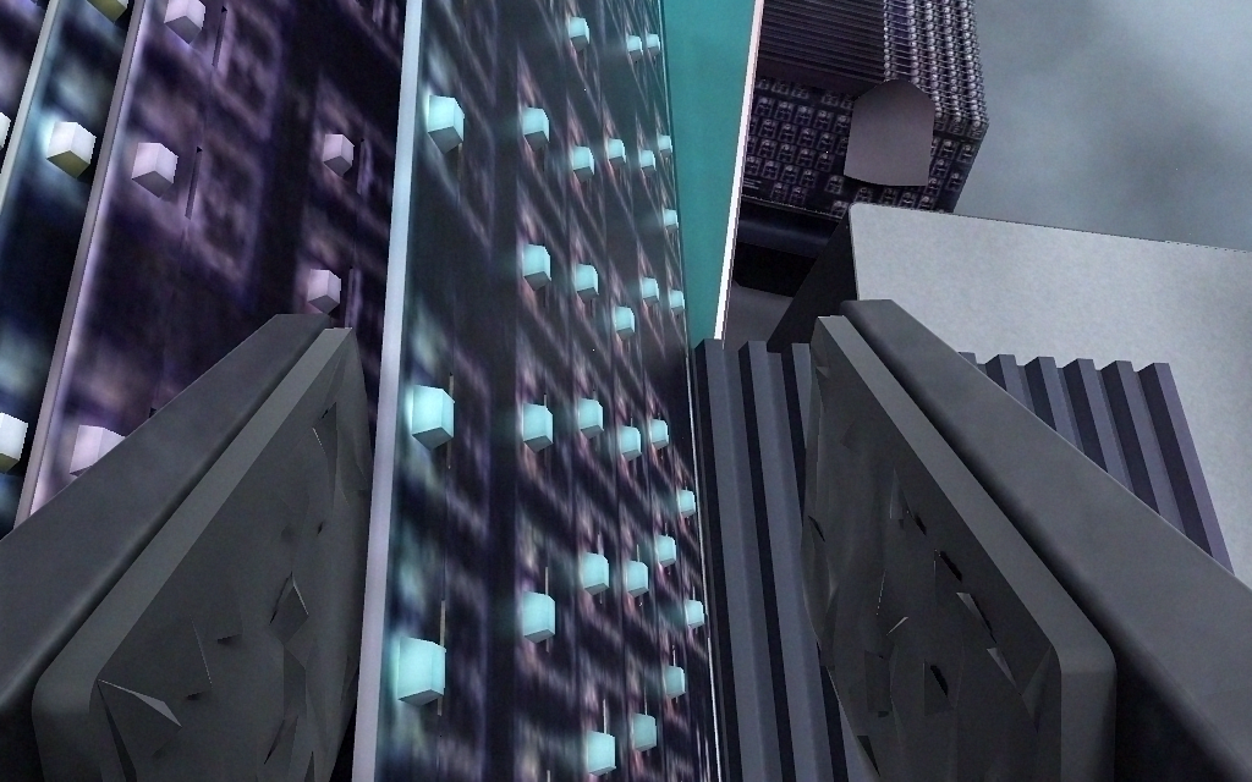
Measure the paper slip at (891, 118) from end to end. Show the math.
True span ≈ 9.7 cm
Endpoints: (885, 184), (896, 79)
Span in the image = √((896 - 885)² + (184 - 79)²) = 106 px
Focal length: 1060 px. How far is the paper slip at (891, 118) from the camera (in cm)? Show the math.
Distance = focal length × true span / span in the image = 1060 × 9.7 / 106 = 97.0 cm
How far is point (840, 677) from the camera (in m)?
0.07
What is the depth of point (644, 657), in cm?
13.7
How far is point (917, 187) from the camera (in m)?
1.02
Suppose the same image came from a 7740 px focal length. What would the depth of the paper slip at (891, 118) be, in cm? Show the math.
Distance = focal length × true span / span in the image = 7740 × 9.7 / 106 = 708.3 cm
